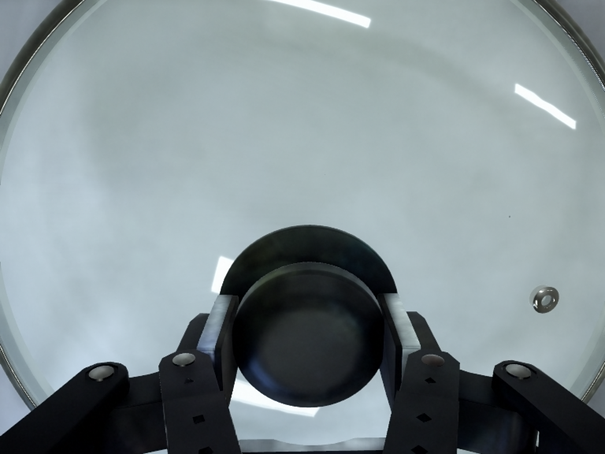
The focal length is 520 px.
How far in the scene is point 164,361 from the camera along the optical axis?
0.414 ft

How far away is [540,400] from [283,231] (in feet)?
0.28

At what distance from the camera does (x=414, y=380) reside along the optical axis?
118 millimetres

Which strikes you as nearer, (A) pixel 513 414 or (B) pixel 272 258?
(A) pixel 513 414

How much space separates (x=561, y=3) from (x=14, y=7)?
0.717 feet

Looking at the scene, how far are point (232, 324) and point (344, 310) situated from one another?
0.111ft

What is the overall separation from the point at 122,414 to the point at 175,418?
26 mm

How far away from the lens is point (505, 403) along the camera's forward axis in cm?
11.8

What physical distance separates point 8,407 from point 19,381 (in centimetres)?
7.7

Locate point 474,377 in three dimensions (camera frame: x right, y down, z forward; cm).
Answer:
(4.2, 3.7, 12.8)

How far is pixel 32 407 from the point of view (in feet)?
0.68

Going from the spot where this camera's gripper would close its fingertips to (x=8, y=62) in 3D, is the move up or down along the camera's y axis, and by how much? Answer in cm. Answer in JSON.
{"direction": "up", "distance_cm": 9.7}

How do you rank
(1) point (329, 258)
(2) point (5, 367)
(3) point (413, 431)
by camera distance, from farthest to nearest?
(2) point (5, 367)
(1) point (329, 258)
(3) point (413, 431)

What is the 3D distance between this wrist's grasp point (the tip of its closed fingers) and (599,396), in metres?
0.18

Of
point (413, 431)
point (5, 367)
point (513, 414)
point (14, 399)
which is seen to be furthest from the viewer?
point (14, 399)

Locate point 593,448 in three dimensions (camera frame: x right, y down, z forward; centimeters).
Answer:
(5.3, 4.1, 9.6)

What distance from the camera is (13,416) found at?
0.872ft

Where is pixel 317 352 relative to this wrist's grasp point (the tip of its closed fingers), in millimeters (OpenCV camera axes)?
(2, 7, -24)

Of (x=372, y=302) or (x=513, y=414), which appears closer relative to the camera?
(x=513, y=414)

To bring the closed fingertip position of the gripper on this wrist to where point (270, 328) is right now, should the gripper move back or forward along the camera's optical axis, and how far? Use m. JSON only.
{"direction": "back", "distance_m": 0.026}

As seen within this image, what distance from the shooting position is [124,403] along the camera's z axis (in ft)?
0.39

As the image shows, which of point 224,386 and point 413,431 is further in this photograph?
point 224,386

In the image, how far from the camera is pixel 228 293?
0.17 m

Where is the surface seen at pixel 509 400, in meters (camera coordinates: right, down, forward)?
(0.045, 0.038, 0.115)

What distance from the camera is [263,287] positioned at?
148mm

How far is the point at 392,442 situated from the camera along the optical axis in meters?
0.09
